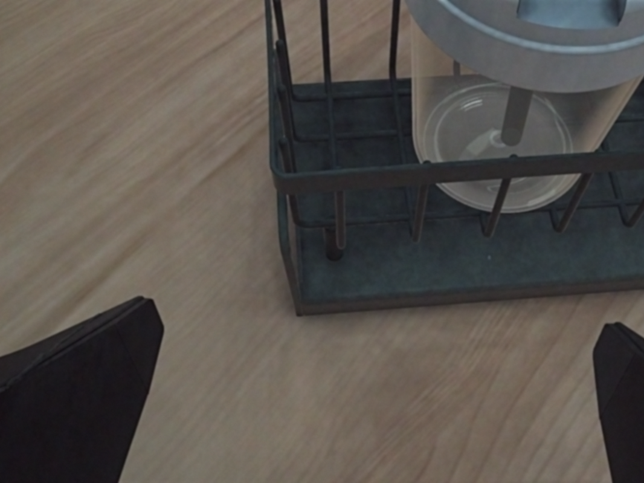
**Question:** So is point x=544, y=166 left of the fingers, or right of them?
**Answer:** right

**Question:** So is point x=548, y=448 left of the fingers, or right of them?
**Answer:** right

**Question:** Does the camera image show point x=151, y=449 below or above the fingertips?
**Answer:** below

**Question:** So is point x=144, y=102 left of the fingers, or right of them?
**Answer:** left

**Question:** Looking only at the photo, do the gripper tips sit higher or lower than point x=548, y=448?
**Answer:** higher

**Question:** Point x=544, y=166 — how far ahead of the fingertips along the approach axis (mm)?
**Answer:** around 85 millimeters

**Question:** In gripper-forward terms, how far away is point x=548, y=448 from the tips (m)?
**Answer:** around 0.046 meters

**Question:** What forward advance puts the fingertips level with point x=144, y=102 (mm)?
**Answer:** around 191 millimeters

